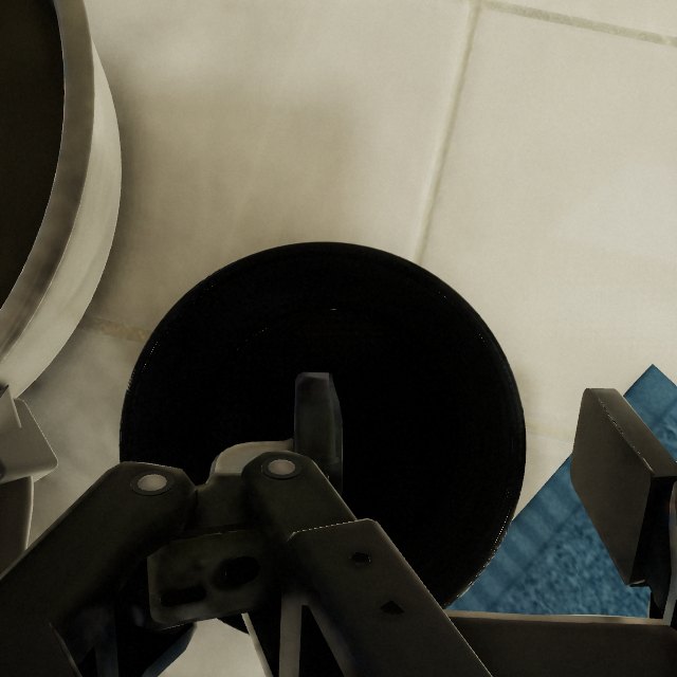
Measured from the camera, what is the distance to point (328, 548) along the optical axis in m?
0.09

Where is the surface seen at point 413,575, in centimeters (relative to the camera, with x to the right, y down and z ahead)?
(0.8, 2.6, 9.0)

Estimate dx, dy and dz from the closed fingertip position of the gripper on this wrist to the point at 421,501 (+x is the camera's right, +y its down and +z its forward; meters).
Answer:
(-0.002, 0.026, 0.040)

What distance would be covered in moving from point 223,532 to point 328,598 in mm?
31

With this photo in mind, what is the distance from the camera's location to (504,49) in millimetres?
222

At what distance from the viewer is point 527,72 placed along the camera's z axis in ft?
0.73

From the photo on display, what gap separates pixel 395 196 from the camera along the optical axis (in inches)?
8.62

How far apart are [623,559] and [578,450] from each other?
0.03 m

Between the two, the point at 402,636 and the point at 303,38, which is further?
the point at 303,38

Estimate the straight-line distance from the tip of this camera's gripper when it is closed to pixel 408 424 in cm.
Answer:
4.2

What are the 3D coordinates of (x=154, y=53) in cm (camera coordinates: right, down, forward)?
(-5.1, -7.9, 22.4)

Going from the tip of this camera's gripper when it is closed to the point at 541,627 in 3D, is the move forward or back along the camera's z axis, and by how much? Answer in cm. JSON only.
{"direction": "back", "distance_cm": 7.5}

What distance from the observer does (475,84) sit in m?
0.22

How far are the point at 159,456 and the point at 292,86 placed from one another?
0.11 m

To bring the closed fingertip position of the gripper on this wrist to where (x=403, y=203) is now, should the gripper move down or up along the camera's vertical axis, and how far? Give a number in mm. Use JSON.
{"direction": "up", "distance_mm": 53}

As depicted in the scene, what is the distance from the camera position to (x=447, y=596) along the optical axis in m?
0.15

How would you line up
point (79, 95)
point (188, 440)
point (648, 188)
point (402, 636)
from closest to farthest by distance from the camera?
point (402, 636) → point (79, 95) → point (188, 440) → point (648, 188)

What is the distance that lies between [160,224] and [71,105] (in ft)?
0.20

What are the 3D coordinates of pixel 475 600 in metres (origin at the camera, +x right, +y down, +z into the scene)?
(0.035, 0.068, 0.209)

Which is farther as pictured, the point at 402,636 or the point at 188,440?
the point at 188,440

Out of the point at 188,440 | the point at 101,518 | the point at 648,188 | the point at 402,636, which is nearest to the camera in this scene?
the point at 402,636

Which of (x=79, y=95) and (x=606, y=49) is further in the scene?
(x=606, y=49)

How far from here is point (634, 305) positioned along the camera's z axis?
0.705 ft

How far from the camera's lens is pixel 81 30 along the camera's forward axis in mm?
163

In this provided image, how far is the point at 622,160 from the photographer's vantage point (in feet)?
0.72

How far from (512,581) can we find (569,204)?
0.10 m
